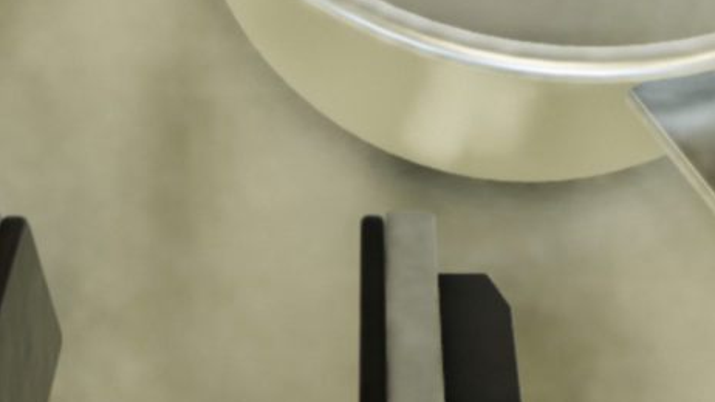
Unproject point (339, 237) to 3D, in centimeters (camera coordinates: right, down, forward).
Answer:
(-0.4, 0.7, 23.8)

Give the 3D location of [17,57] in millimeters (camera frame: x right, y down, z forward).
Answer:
(-73, -31, 249)

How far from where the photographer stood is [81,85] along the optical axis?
9.74 inches

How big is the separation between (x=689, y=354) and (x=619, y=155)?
4.7 cm

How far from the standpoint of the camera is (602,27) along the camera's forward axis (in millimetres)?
247

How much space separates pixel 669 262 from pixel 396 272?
5.53 inches

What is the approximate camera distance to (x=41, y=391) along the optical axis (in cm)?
12.0

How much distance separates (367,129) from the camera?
0.22 meters

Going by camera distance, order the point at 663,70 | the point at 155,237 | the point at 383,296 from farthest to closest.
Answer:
the point at 155,237 → the point at 663,70 → the point at 383,296

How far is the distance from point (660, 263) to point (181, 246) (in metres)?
0.10

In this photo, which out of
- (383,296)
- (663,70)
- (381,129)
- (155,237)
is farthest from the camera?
(155,237)

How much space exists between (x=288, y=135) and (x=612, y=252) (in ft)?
0.23

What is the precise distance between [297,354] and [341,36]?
74 mm

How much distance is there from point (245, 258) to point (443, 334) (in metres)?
0.13

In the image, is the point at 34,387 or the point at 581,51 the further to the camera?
the point at 581,51

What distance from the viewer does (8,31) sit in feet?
0.82

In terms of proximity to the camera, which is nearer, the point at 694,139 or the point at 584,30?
the point at 694,139

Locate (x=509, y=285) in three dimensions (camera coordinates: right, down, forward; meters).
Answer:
(0.031, 0.017, 0.235)

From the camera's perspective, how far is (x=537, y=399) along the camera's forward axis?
22.8 centimetres

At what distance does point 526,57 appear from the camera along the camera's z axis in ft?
0.53

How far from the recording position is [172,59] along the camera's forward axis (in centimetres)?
24.9

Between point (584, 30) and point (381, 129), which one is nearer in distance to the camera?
point (381, 129)

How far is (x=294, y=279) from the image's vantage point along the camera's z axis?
236 millimetres
